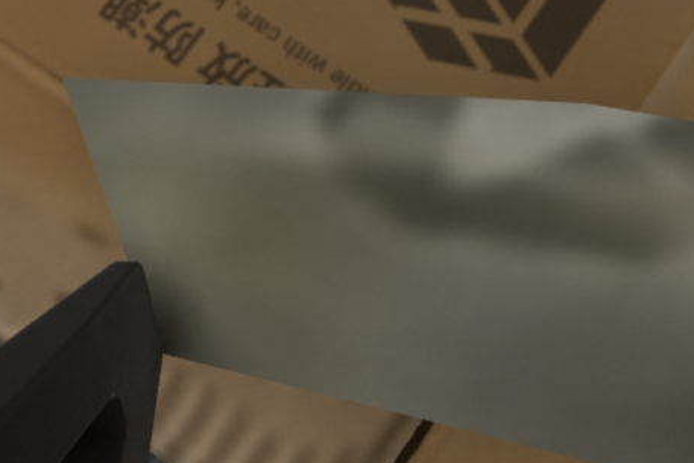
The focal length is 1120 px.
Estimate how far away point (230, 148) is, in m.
0.132
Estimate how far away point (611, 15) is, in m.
0.202
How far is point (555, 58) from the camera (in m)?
0.201
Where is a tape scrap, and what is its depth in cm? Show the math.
Pixel: (299, 216)
Edge pixels: (500, 438), (556, 101)
Apparent size = sqrt((556 - 500)^2 + (438 - 101)^2) = 342 px
Physical size: about 4.0 cm
Depth = focal length * physical size / apparent size = 1120 * 4.0 / 342 = 13.1 cm
